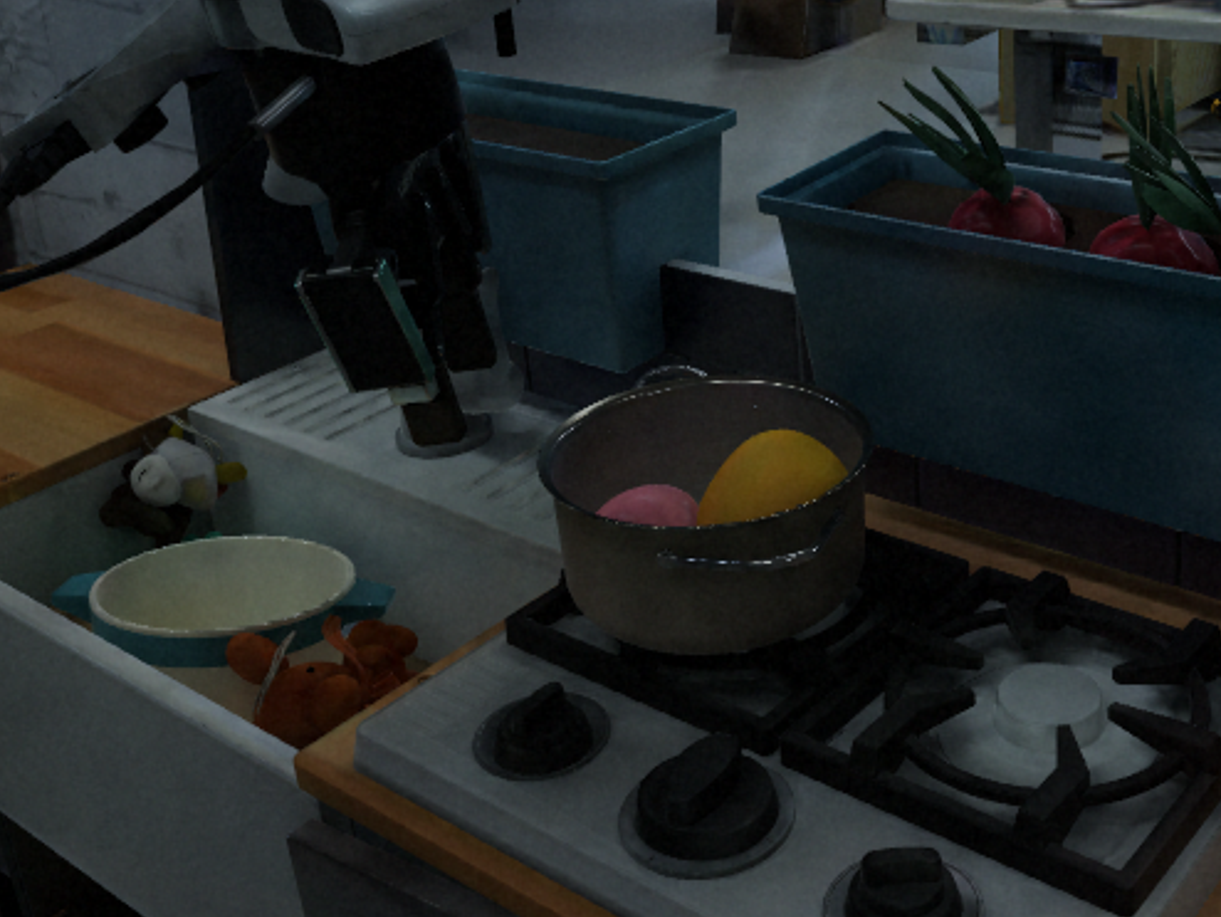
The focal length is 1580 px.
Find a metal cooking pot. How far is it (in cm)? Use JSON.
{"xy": [678, 436], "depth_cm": 66.8}
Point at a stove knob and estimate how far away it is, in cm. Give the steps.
Location: (683, 802)
Edges: (645, 843), (764, 768)
Size in the image = sqrt((764 - 645)^2 + (843 - 768)^2) = 141 px
Physical size ≈ 4.7 cm
Depth = focal length * physical size / size in the image = 1580 * 4.7 / 141 = 52.7 cm
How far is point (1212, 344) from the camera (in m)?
0.570
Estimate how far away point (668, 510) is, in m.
0.602
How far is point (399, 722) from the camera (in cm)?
58.7
